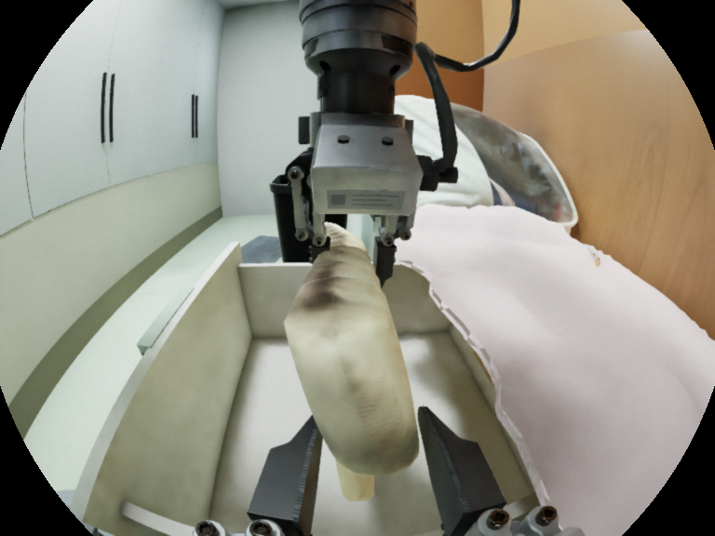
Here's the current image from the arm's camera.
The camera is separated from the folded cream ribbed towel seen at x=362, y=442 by 7 centimeters.
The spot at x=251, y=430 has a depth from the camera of 34 centimeters.
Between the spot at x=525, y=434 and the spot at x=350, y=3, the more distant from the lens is the spot at x=525, y=434.
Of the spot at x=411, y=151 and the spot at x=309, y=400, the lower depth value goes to the spot at x=309, y=400.
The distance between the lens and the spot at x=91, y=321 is 78 centimeters.
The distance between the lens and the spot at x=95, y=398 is 51 centimeters.
